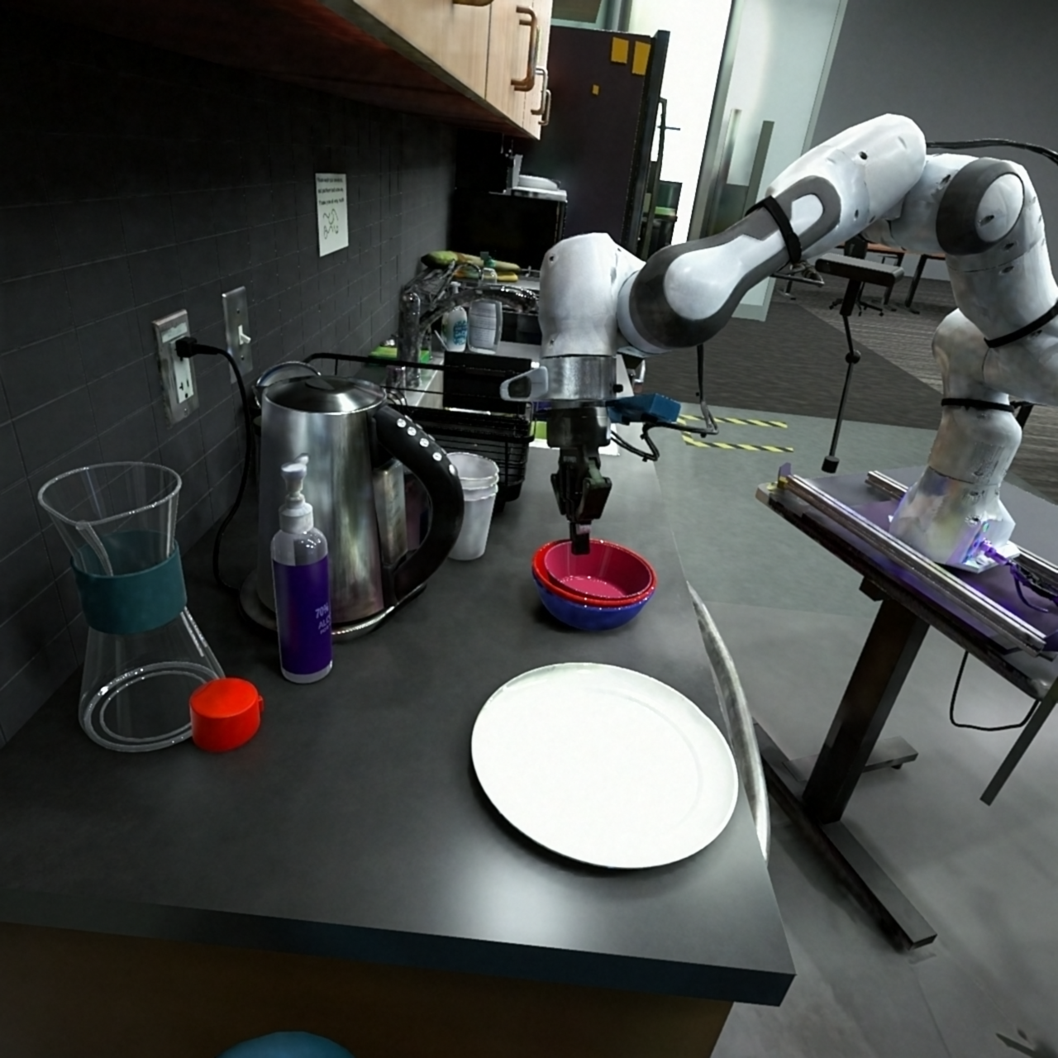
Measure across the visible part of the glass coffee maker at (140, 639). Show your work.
True span: about 23.0 cm
Edges: (108, 463), (161, 748)
Span in pixels = sqrt((161 - 108)^2 + (748 - 463)^2) = 290 px
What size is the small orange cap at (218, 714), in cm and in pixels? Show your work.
True span: about 6.1 cm
Edges: (190, 717), (262, 710)
Span in pixels = sqrt((262 - 190)^2 + (717 - 710)^2) = 72 px
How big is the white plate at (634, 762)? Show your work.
True span: about 22.3 cm
Edges: (475, 722), (733, 808)
Span in pixels = sqrt((733 - 475)^2 + (808 - 722)^2) = 272 px
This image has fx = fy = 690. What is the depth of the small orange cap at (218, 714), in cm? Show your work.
Depth = focal length * true span / span in pixels = 690 * 6.1 / 72 = 58.5 cm
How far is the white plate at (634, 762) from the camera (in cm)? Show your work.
Depth = focal length * true span / span in pixels = 690 * 22.3 / 272 = 56.6 cm
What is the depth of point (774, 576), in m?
2.607
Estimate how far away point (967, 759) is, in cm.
185.3
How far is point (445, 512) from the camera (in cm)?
65.4
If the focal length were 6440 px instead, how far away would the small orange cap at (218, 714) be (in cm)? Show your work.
Depth = focal length * true span / span in pixels = 6440 * 6.1 / 72 = 545.6 cm
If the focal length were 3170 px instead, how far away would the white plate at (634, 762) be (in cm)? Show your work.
Depth = focal length * true span / span in pixels = 3170 * 22.3 / 272 = 259.9 cm
